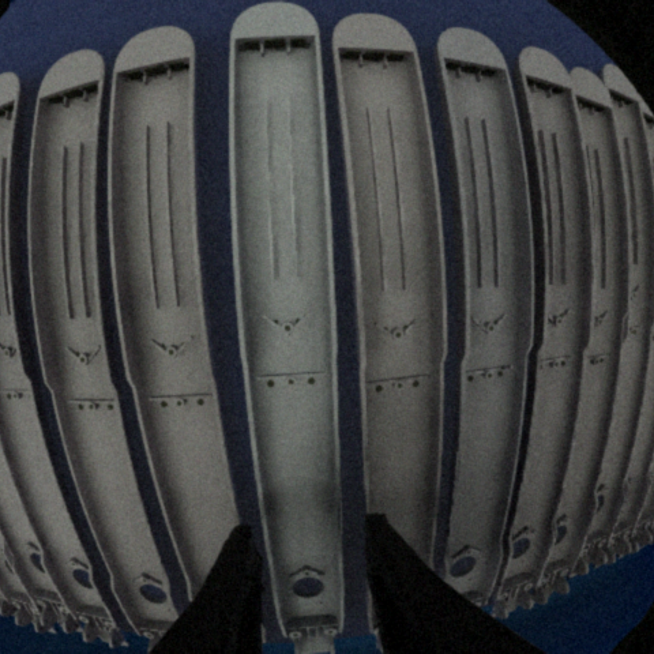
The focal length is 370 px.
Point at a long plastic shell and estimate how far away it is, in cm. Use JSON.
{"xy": [590, 115], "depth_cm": 10.6}
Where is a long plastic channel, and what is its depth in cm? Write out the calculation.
Pixel: (273, 53)
Edge pixels: (238, 331), (336, 326)
Size in the image = √((336 - 238)² + (331 - 326)²) = 98 px
Physical size ≈ 2.8 cm
Distance = focal length × physical size / size in the image = 370 × 2.8 / 98 = 10.6 cm
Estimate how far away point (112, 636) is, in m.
0.113
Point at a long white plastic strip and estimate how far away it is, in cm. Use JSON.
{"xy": [478, 121], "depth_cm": 10.6}
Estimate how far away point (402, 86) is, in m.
0.101
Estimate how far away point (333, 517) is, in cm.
12.2
